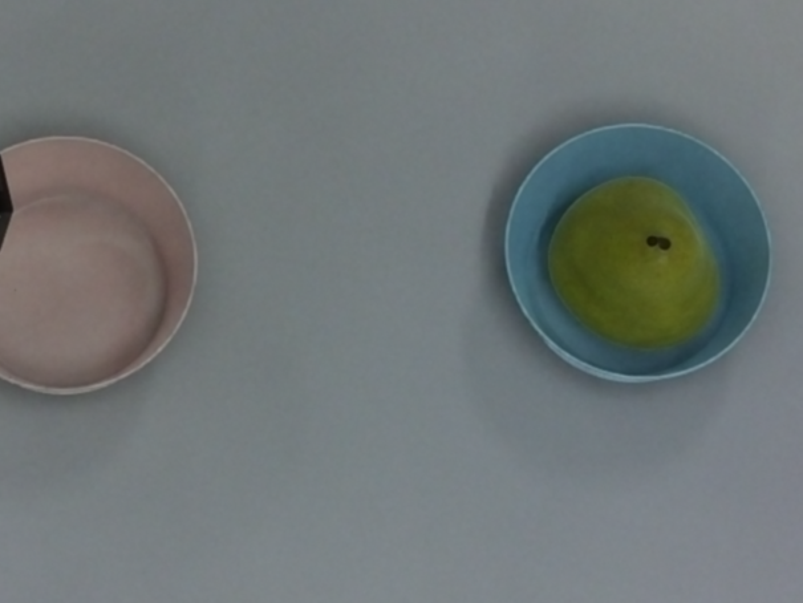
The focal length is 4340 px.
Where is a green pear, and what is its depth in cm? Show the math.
Position in the image: (601, 253)
Edges: (593, 188), (671, 346)
Apparent span = sqrt((671 - 593)**2 + (346 - 188)**2) = 176 px
Actual span ~ 7.8 cm
Depth = focal length * actual span / apparent span = 4340 * 7.8 / 176 = 192.3 cm
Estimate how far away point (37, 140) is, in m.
1.941
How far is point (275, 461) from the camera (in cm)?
194.3
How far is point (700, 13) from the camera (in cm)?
201.1
